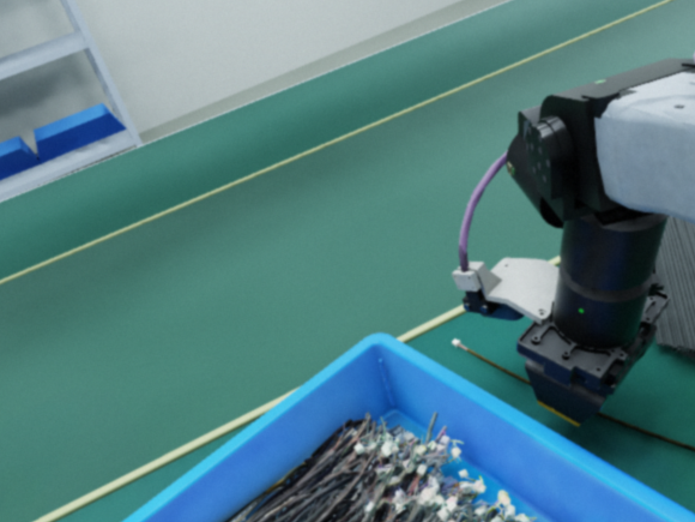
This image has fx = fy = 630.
Can you tell how far the spot at (463,238) is from the camera? [cm] Tell me briefly.
Somewhere near 47 centimetres.
Can you tell me which is farther away, the spot at (422,217) or the spot at (78,174)? Tell me briefly.
the spot at (78,174)
How far into the scene is the spot at (26,288), counting from the camera? [cm] Tell me briefly.
I'd estimate 95 centimetres.
How far are the spot at (495,97) and the spot at (161,178) from each other? [cm] Tell me briefly.
They're about 63 centimetres apart.
